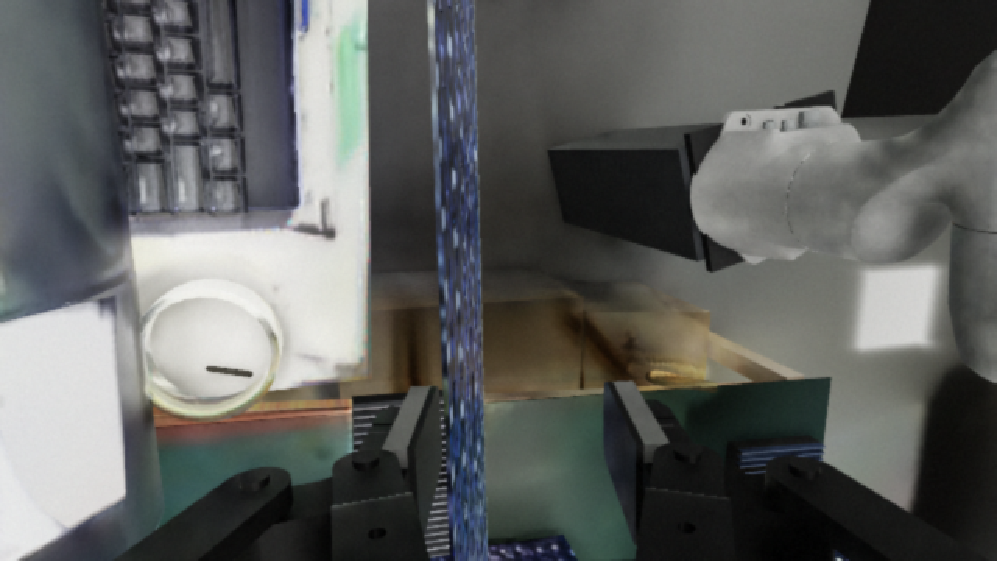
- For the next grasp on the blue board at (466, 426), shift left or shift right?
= left
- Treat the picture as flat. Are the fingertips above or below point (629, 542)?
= above
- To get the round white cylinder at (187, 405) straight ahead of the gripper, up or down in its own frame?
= down
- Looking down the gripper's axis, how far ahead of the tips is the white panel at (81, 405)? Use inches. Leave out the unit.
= 3.6
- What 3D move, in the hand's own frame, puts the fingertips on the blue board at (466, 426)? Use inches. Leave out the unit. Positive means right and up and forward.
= -0.7, -1.3, +2.8
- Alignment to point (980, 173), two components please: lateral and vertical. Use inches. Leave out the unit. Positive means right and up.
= +12.4, +2.1
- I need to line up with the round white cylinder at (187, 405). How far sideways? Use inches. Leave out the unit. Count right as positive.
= -7.8
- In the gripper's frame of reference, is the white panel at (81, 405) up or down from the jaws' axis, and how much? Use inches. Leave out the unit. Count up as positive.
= -1.4
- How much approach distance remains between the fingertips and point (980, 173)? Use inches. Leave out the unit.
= 11.2
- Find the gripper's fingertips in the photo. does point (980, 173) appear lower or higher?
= higher
